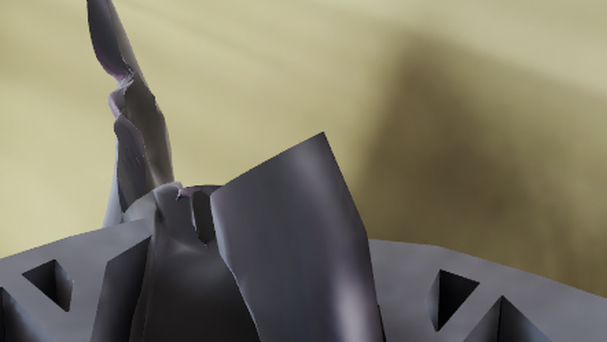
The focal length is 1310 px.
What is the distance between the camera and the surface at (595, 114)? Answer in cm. 20.6
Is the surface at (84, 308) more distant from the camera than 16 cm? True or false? false
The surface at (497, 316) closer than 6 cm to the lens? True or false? false
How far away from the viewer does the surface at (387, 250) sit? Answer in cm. 11.4
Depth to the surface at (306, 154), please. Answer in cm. 8.7
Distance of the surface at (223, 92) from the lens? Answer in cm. 28.7
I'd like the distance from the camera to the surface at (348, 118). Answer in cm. 25.4
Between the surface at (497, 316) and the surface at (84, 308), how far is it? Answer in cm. 3.1
